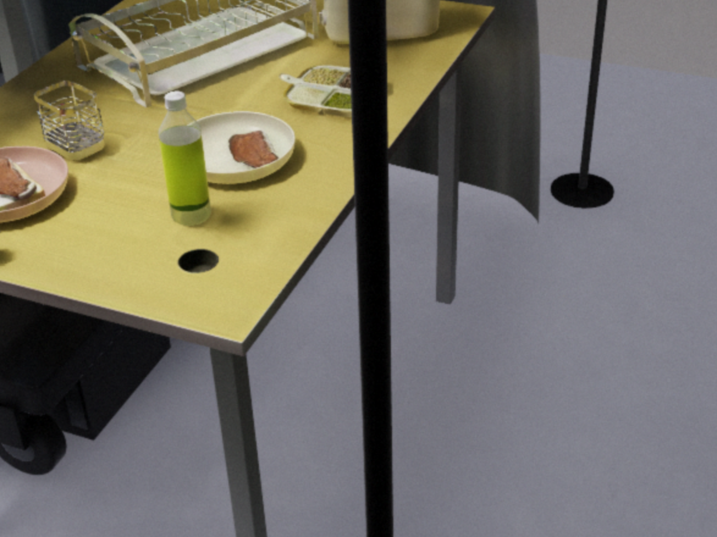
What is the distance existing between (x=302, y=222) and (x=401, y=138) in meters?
0.325

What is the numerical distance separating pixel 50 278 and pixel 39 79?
2.237ft

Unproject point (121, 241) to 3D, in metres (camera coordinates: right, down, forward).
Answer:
(-0.366, -0.042, 1.709)

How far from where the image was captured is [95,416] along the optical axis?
7.720 ft

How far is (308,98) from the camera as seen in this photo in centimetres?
204.9

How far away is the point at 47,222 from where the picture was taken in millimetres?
1757

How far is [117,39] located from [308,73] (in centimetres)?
46.2

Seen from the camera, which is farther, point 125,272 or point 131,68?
point 131,68

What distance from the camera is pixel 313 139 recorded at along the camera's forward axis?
6.393 ft

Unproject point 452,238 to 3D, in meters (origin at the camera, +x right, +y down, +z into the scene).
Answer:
(0.226, -0.072, 2.669)

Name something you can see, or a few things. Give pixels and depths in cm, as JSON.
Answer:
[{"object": "silver wire utensil basket", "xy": [65, 136], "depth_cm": 187.7}]

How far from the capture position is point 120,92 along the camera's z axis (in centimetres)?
211.9

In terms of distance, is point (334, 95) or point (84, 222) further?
point (334, 95)

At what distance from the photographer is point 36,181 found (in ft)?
5.965

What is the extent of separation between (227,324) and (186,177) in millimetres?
271

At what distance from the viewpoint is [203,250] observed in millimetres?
1684

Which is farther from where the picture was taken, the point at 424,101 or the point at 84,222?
the point at 424,101

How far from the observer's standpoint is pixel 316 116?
2017 millimetres
